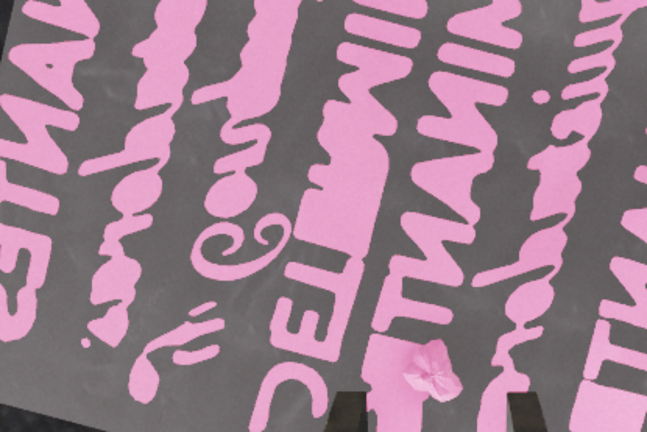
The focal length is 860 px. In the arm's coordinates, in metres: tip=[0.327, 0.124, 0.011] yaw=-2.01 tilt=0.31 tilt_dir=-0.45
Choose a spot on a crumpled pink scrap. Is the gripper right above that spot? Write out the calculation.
Crumpled pink scrap: at (440, 378)
Spot straight below the gripper: (438, 406)
Error right in the picture ≈ 0.001 m
Error up in the picture ≈ 0.009 m
Picture right, in the arm's axes = (cos(yaw), sin(yaw)) = (cos(-2.01), sin(-2.01)) = (-0.425, -0.905)
Picture up, in the arm's axes = (-sin(yaw), cos(yaw)) = (0.905, -0.425)
Move = error right × picture right + error up × picture up = 0.001 × (-0.425, -0.905) + 0.009 × (0.905, -0.425) = (0.008, -0.005) m
Target = tip + move = (0.327, 0.124) + (0.008, -0.005) = (0.335, 0.119) m
Distance to move = √(0.008² + (-0.005)²) = 0.009 m
Lined up (within 0.02 m)? 0.009 < 0.02, so yes
